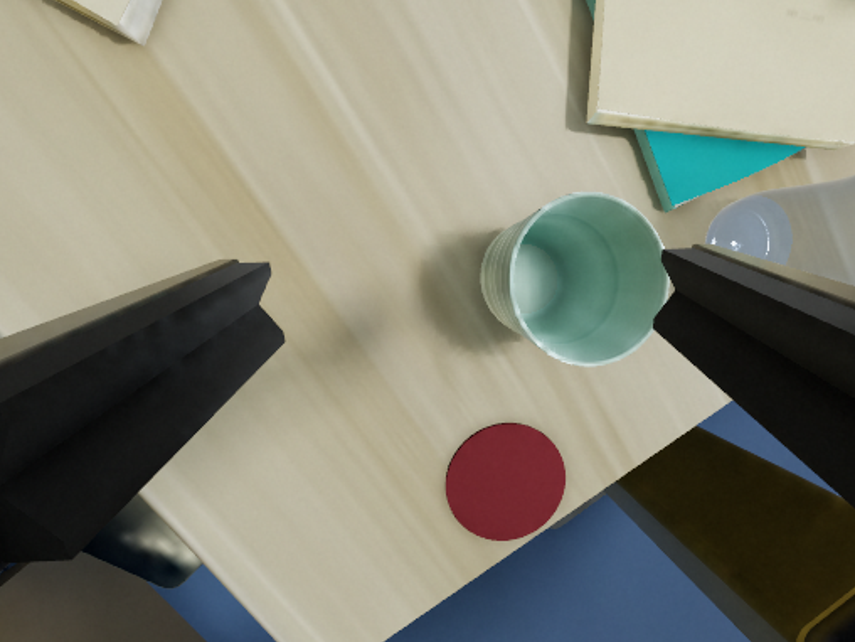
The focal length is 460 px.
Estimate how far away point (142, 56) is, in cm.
26.0
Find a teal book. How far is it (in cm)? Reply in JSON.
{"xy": [677, 179], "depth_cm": 31.6}
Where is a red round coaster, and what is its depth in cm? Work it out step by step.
Location: (519, 467)
Endpoints: (446, 481), (565, 481)
Size in the image = 565 − 446 = 119 px
True size ≈ 9.1 cm
Depth = focal length × true size ÷ size in the image = 460 × 9.1 ÷ 119 = 35.2 cm
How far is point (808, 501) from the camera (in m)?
0.503
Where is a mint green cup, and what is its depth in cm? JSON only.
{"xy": [546, 282], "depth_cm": 32.2}
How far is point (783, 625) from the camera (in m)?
0.418
